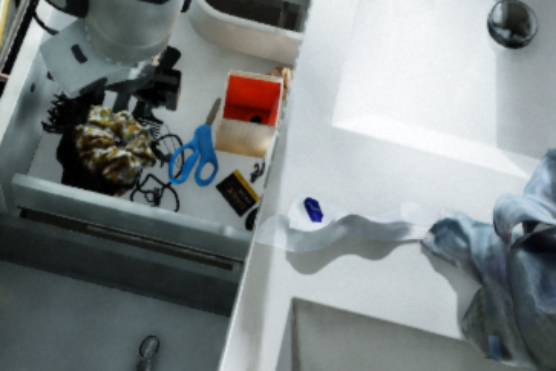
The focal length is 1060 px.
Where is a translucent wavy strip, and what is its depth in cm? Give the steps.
Position in the image: (310, 216)
Edge pixels: (266, 220), (427, 232)
Size in pixels = √((427 − 266)² + (232 − 220)²) = 161 px
True size ≈ 16.8 cm
Distance from the camera = focal length × true size ÷ size in pixels = 1060 × 16.8 ÷ 161 = 110.6 cm
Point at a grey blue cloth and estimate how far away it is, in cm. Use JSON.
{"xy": [544, 278], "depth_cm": 100.8}
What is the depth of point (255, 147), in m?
1.36
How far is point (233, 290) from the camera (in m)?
1.26
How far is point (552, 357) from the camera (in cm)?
97.2
